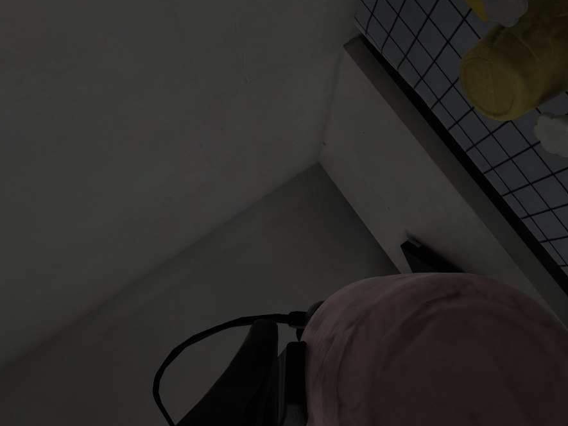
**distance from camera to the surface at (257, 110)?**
0.798 meters from the camera.

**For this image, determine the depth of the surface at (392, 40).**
Roughly 0.660 meters.

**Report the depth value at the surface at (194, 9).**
Approximately 0.487 meters.

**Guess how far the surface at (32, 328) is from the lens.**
I'd estimate 1.075 meters.

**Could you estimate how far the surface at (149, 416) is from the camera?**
Around 1.200 meters.

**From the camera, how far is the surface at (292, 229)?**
Roughly 1.305 meters.

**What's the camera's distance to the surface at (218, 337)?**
1.242 meters, roughly.

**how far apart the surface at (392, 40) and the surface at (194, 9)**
Around 0.303 meters, point to point.

